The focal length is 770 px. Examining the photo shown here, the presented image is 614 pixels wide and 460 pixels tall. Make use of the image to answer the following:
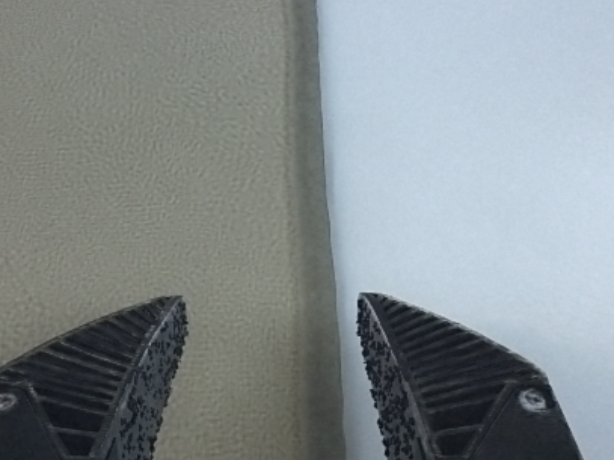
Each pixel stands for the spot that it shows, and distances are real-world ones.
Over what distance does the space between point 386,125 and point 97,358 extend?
16.6 centimetres

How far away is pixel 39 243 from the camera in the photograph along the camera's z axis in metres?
0.25

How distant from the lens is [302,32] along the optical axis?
0.31m

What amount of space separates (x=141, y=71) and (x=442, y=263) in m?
0.14

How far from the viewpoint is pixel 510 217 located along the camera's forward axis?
0.26m

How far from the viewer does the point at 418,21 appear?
323 millimetres

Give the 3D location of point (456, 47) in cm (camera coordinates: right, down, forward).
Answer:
(6.0, -7.3, 31.4)

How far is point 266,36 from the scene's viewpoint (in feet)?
1.01

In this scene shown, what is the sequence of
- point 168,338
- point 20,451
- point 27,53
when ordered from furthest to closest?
point 27,53 → point 168,338 → point 20,451

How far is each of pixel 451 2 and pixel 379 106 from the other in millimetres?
70

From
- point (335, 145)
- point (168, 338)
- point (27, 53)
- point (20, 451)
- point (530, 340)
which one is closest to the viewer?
point (20, 451)

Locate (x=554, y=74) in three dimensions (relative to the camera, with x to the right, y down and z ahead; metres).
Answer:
(0.096, -0.060, 0.305)

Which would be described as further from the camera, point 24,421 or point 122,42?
point 122,42

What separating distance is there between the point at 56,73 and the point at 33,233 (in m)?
0.07

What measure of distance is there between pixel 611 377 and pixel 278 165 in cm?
12.7

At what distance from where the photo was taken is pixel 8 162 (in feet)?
0.88

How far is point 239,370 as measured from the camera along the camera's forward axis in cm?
22.4

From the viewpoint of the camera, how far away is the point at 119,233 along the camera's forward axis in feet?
0.83

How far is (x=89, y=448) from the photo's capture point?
0.428ft

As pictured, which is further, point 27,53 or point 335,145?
point 27,53

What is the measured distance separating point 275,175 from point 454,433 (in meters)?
0.15

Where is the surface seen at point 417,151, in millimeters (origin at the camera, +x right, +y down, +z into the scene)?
(40, -28, 281)

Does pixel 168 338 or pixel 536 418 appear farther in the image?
pixel 168 338
